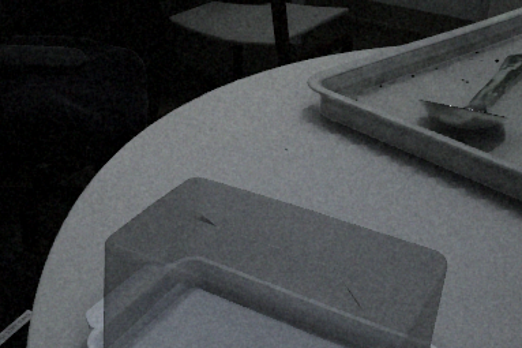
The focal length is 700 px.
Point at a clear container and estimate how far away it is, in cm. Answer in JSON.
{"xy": [331, 317], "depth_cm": 26.5}
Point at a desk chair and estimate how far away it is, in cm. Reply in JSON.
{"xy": [40, 107], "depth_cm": 135.1}
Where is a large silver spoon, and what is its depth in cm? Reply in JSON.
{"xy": [506, 74], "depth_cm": 69.9}
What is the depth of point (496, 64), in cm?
73.6
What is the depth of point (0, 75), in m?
1.166
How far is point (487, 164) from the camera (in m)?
0.505
